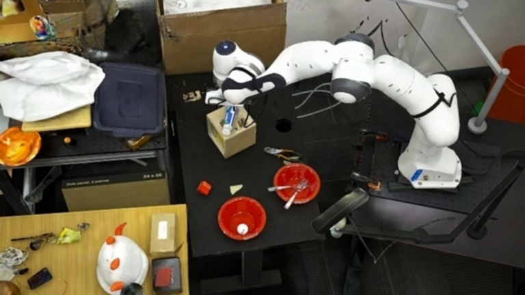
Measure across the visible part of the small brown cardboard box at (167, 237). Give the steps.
True size ≈ 15.9 cm
Edge pixels: (167, 213), (167, 256)
Size in pixels = 256 - 213 = 43 px
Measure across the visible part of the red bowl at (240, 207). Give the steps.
True size ≈ 17.5 cm
Edge pixels: (218, 218), (265, 218)
Size in pixels = 265 - 218 = 47 px
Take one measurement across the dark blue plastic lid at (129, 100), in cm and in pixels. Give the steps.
True size ≈ 26.2 cm
Edge pixels: (95, 97), (163, 103)
Size in pixels = √((163 - 95)² + (103 - 97)²) = 68 px
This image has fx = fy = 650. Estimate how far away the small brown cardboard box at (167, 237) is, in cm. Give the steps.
Depth = focal length · true size / size in pixels = 650 · 15.9 / 43 = 240.3 cm
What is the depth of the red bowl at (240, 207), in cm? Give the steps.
Depth = focal length · true size / size in pixels = 650 · 17.5 / 47 = 242.0 cm
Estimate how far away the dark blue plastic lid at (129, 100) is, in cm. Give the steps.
Depth = focal length · true size / size in pixels = 650 · 26.2 / 68 = 250.4 cm
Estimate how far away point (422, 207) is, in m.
2.293
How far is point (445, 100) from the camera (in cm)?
198.6
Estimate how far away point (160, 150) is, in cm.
253.6
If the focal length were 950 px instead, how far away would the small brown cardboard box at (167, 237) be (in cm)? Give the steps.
Depth = focal length · true size / size in pixels = 950 · 15.9 / 43 = 351.3 cm
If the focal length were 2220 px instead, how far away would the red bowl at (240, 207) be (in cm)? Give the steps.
Depth = focal length · true size / size in pixels = 2220 · 17.5 / 47 = 826.6 cm
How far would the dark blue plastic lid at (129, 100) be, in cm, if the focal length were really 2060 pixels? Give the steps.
Depth = focal length · true size / size in pixels = 2060 · 26.2 / 68 = 793.7 cm
